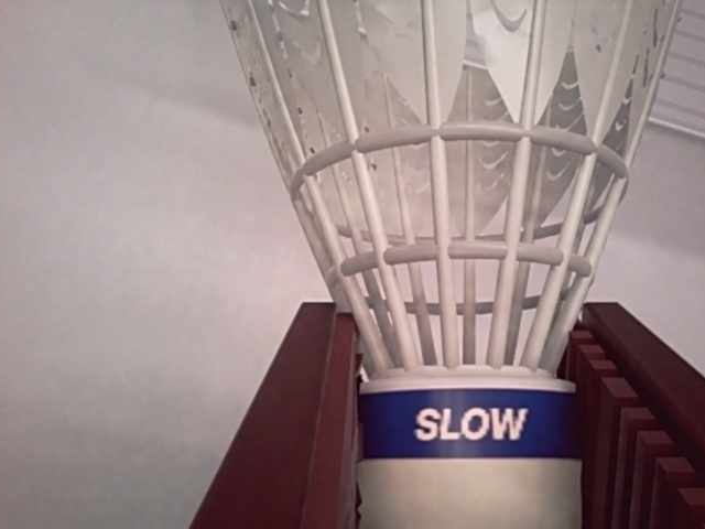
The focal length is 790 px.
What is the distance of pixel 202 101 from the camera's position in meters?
0.209

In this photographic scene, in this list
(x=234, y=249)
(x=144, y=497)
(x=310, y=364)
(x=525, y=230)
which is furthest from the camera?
(x=234, y=249)

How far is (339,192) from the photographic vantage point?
108 mm

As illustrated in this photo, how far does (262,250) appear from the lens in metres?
0.192

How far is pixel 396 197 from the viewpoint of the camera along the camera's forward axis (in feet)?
0.369

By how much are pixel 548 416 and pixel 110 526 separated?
11.6cm

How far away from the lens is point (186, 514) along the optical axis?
0.536ft

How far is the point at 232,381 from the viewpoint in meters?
0.177

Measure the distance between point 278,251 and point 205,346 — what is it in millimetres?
29

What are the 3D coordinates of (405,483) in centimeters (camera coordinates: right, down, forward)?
(0.5, 2.0, 7.2)

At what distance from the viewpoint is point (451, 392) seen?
0.237ft

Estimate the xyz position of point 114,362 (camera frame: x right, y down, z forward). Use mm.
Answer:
(-52, 21, 175)

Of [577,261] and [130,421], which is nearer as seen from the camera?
[577,261]

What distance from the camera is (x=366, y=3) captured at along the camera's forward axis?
0.073 m

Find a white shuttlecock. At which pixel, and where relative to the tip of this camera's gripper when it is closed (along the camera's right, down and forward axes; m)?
[521, 434], offset (0.004, 0.001, -0.016)

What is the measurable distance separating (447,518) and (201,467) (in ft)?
0.353

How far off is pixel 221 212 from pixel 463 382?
5.20 inches

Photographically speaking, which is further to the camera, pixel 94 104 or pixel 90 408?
pixel 94 104
